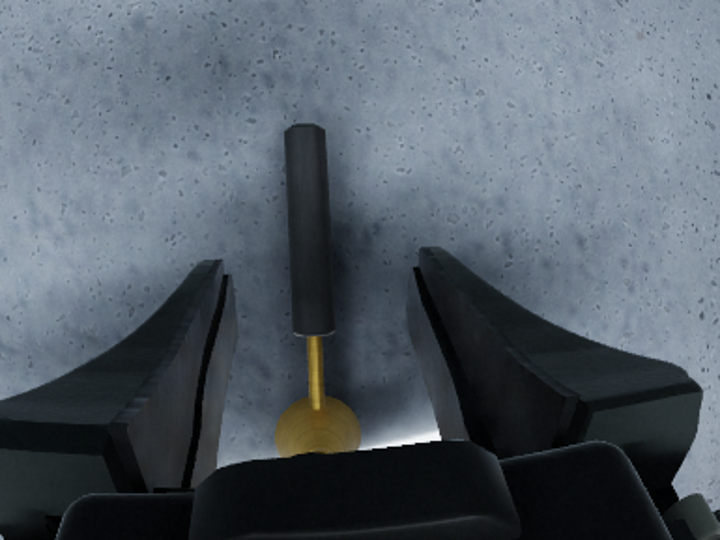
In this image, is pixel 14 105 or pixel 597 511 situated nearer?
pixel 597 511

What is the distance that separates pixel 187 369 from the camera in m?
0.082

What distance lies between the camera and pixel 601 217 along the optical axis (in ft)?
0.554

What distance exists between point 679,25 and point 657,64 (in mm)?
22

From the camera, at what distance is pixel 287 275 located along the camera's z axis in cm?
15.9

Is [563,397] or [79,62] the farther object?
[79,62]

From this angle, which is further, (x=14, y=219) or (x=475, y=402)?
(x=14, y=219)

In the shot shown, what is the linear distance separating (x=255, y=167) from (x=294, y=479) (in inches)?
5.31

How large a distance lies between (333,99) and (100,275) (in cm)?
8.4

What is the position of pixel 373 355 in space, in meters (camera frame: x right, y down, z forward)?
(0.004, 0.024, 0.160)

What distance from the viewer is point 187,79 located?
0.517 feet

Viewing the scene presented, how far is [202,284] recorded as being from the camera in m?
0.100

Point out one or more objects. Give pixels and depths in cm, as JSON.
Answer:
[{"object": "snuffer", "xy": [313, 283], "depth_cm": 14.8}]

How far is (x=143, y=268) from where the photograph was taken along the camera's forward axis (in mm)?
155

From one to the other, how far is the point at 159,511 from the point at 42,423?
25 mm

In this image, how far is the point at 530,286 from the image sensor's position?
166 mm

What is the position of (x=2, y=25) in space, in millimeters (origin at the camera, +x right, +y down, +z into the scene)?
(-114, -79, 152)

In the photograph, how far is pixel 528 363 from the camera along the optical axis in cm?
7.0
